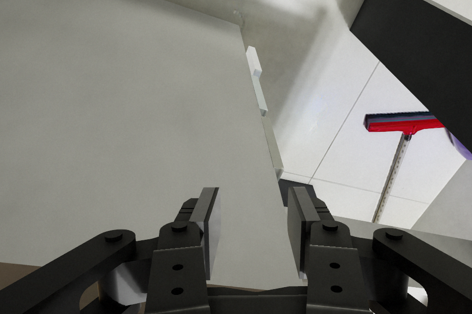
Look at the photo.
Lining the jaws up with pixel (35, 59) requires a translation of eleven inches to the left and two inches up.
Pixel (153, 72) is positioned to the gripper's left.
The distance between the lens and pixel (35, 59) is eighteen inches.
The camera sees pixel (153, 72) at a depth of twenty-one inches.
